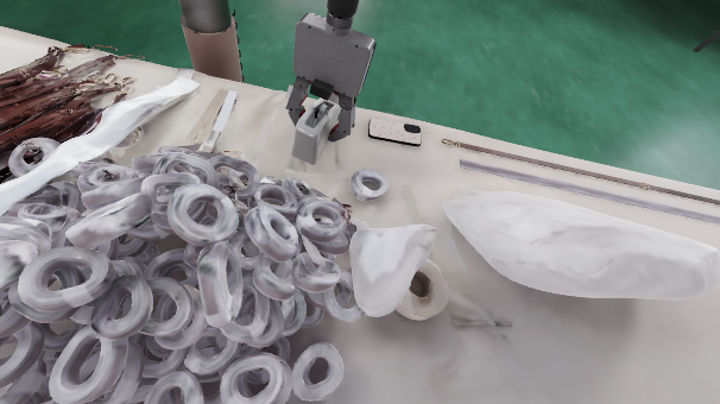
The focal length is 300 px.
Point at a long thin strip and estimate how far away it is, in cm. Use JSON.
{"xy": [587, 189], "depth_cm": 88.2}
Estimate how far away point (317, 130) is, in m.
0.653
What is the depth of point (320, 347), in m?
0.508
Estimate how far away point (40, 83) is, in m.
0.725
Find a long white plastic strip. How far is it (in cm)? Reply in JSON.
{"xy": [131, 114], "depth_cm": 70.3}
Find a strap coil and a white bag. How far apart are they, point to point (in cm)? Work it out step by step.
Strap coil: at (202, 194), depth ~ 44.9 cm
White bag: at (374, 294), depth ~ 47.4 cm
Offset across the image ~ 30.5 cm
Depth offset = 47.4 - 44.9 = 2.5 cm
Straight-line distance = sqrt(offset across the image**2 + depth offset**2) = sqrt(30.5**2 + 2.5**2) = 30.6 cm
